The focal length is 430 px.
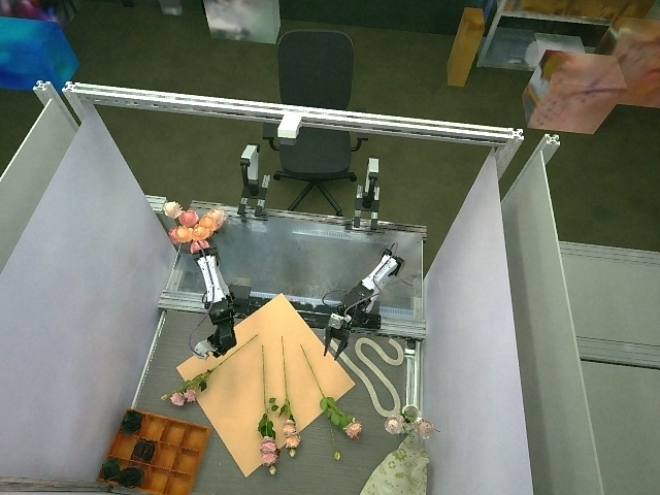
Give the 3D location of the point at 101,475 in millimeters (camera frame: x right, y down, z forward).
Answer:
(-857, 857, 1609)

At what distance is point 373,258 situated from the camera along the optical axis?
214.3 centimetres

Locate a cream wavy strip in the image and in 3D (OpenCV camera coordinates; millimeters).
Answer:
[396, 400], at (280, 645, 1808)

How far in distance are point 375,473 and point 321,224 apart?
46.15 inches

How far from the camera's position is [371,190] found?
2.034 m

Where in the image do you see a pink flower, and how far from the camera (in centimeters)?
(271, 452), 163.3 centimeters

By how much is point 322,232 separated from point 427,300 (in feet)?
2.057

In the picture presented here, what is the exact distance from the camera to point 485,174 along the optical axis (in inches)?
53.26

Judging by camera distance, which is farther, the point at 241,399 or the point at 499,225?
the point at 241,399

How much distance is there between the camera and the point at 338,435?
5.697ft

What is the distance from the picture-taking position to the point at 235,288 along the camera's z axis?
201.7 centimetres

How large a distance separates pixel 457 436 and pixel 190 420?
1.053m

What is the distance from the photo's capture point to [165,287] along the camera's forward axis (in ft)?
6.743

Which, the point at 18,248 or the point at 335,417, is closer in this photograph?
the point at 18,248

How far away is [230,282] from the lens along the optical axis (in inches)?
80.80

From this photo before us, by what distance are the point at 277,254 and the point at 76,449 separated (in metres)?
1.117

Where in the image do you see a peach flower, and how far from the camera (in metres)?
[351, 425], 1.711 metres

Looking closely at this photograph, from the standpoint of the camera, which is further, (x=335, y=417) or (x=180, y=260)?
(x=180, y=260)

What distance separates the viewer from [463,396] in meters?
1.330

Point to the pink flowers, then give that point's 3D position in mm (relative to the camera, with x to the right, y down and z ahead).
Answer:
(178, 399), at (-613, 617, 1740)

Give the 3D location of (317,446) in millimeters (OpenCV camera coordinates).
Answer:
(-52, 793, 1715)
